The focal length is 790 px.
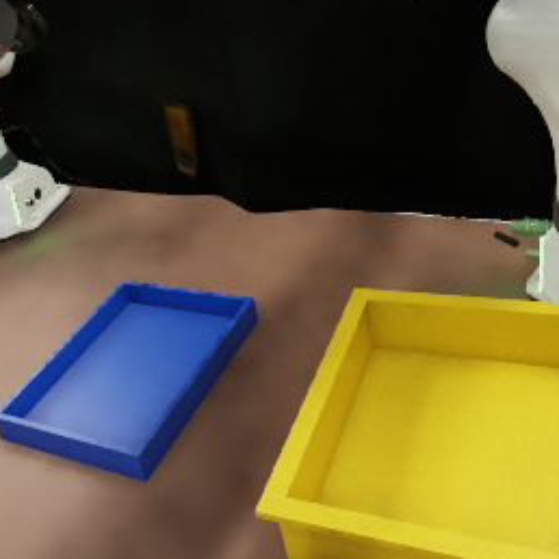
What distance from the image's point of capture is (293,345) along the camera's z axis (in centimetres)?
107.8

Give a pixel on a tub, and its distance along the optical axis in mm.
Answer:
(391, 460), 888 mm

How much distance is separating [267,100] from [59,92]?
0.47m

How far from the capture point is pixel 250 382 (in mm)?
1030

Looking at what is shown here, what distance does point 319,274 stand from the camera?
1.21 metres

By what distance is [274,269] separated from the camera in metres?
1.24

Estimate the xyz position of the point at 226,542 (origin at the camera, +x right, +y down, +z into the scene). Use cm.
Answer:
(-5.7, 25.9, 83.5)

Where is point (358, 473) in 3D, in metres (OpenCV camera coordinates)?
(0.078, 0.197, 0.879)

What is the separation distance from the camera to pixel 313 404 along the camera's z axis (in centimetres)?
86.3

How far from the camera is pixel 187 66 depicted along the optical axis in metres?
1.34

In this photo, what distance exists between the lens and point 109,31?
1.35 m

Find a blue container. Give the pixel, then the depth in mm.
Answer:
[72,397], 1049 mm

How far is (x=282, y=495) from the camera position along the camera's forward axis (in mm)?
770
